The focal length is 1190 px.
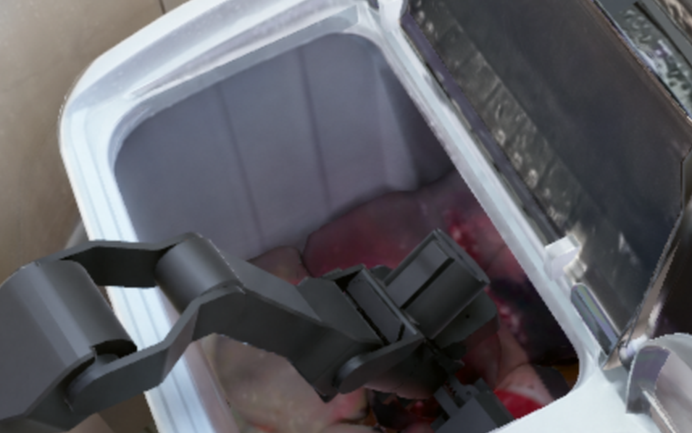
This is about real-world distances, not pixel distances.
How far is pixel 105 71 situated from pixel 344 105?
0.23m

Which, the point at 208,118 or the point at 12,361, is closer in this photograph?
the point at 12,361

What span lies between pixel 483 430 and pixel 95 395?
407 millimetres

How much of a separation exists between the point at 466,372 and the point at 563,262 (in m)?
0.35

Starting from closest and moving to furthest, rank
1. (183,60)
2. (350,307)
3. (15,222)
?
(350,307)
(183,60)
(15,222)

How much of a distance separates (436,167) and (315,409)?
27.3 cm

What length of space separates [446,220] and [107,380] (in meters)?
0.64

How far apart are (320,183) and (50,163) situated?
255 millimetres

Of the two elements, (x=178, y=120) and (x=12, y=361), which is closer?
(x=12, y=361)

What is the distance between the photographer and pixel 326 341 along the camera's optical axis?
31.29 inches

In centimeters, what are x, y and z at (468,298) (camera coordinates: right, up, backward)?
(9.0, -6.0, -87.7)

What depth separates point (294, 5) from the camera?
3.065 feet

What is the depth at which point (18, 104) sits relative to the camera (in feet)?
3.38

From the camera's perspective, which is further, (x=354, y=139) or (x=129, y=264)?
(x=354, y=139)

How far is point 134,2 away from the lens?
105.1cm

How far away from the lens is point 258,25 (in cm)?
93.2

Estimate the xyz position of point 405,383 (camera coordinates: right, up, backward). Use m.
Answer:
(0.046, -0.129, -0.922)

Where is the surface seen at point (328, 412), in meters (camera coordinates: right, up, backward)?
(-0.017, -0.184, -1.124)

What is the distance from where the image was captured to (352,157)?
3.694 feet

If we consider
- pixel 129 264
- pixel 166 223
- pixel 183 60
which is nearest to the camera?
pixel 129 264

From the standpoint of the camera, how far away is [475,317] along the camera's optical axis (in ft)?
3.10

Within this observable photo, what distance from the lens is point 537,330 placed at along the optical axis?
1.14 metres

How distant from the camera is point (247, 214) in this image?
1121 millimetres
